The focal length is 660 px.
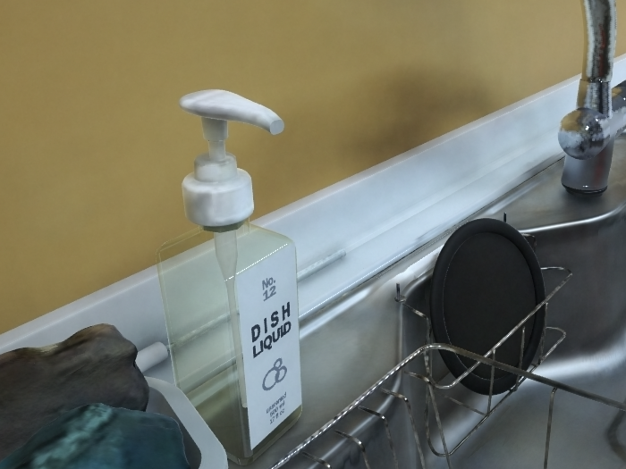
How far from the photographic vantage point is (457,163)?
0.718 meters

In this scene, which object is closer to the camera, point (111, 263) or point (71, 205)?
point (71, 205)

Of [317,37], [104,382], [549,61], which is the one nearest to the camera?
[104,382]

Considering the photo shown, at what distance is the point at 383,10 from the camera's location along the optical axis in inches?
23.40

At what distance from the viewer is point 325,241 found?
1.929ft

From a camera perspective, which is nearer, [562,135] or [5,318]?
[5,318]

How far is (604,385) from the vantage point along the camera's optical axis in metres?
0.687

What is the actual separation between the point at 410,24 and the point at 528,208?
0.743 feet

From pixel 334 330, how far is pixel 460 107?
33.1 cm

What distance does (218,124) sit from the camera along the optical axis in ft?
1.081

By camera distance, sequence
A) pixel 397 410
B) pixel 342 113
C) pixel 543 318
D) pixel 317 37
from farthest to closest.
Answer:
pixel 543 318 → pixel 342 113 → pixel 317 37 → pixel 397 410

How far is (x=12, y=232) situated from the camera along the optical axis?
15.95 inches

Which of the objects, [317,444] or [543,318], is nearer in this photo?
[317,444]

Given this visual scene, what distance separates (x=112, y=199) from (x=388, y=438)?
237 mm

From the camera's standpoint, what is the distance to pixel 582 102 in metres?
0.674

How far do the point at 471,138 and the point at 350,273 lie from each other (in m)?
0.258

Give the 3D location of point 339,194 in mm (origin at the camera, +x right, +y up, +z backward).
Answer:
(24, 35, -588)

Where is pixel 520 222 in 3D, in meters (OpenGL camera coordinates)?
(0.213, 0.012, -0.665)

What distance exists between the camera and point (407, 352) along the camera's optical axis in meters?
0.555

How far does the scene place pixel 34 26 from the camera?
0.390m

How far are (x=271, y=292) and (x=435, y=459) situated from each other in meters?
0.337

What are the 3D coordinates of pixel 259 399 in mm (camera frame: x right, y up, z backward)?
(-30, -94, -376)

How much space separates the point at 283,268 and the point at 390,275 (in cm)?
22.4
